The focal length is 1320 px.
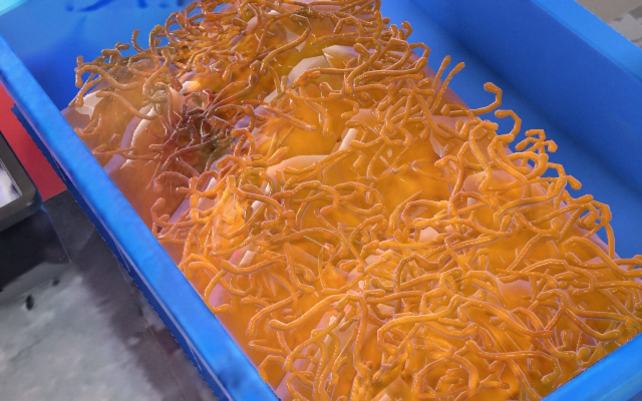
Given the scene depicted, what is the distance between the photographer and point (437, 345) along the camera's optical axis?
91.9cm

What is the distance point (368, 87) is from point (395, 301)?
0.22 metres

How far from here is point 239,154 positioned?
108.4 cm

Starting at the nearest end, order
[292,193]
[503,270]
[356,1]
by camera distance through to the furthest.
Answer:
1. [503,270]
2. [292,193]
3. [356,1]

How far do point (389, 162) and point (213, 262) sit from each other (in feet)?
0.54

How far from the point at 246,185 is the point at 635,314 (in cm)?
31.9

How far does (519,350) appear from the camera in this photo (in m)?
0.91

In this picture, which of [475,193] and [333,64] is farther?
[333,64]

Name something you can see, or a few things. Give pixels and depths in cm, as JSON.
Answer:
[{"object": "tangled orange strands", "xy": [112, 115], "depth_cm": 117.7}]

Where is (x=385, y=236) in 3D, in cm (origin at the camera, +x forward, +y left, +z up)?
(103.1, -5.1, -2.8)

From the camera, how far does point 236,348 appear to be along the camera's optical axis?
0.89 m

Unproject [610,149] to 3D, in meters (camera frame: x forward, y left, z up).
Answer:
(1.084, -0.238, 0.042)

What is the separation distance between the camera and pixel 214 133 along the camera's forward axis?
1.12m

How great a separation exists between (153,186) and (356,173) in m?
0.17

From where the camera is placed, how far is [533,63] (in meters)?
1.12

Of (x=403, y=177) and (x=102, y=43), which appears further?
(x=102, y=43)

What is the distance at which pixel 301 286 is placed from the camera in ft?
3.25

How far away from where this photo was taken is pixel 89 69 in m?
1.19
